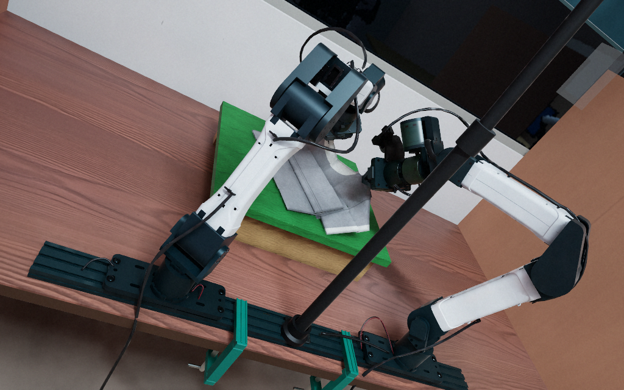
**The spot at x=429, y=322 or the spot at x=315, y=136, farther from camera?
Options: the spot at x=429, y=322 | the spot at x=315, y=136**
the spot at x=429, y=322

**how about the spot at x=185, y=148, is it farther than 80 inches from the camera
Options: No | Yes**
No

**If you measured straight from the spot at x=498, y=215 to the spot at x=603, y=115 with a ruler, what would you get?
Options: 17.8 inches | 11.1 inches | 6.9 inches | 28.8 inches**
17.8 inches

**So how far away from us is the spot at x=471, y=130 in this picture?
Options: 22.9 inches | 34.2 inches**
22.9 inches

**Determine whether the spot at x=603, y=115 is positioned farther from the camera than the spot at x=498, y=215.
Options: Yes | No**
No

